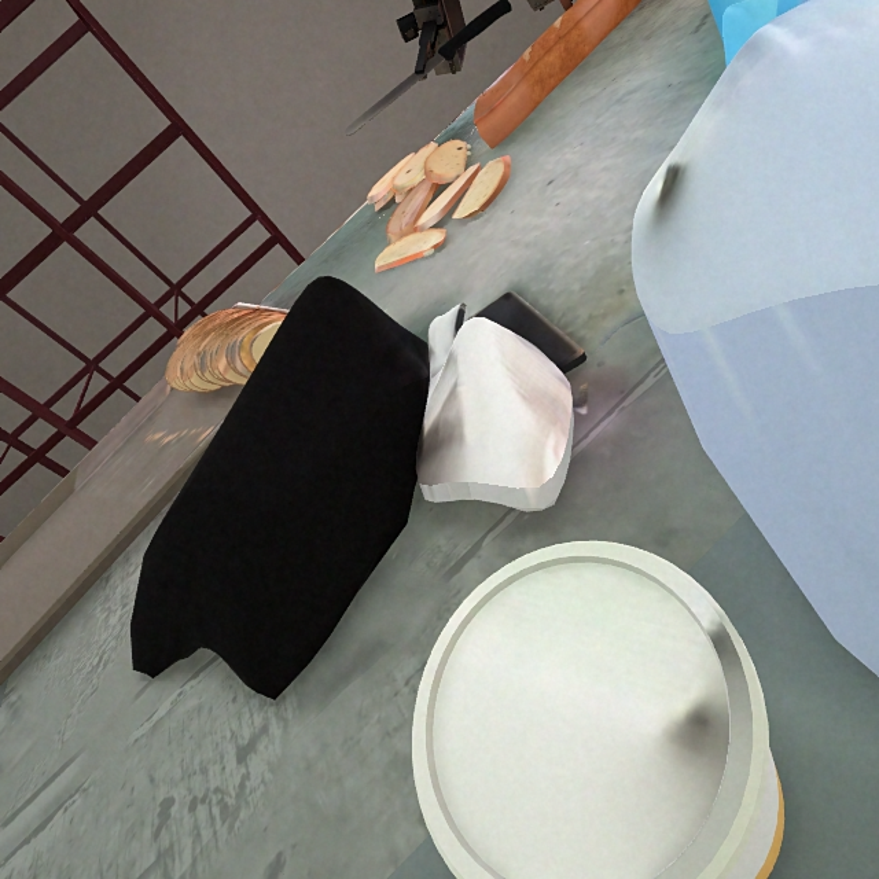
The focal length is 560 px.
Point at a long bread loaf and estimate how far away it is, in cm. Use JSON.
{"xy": [536, 65], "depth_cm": 84.4}
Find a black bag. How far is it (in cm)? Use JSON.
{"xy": [309, 433], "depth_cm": 42.0}
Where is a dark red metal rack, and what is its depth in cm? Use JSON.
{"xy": [65, 228], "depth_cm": 162.5}
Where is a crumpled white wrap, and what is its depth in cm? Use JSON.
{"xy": [488, 383], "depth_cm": 39.4}
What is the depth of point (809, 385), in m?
0.208
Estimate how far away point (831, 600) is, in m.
0.204
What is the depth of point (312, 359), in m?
0.468
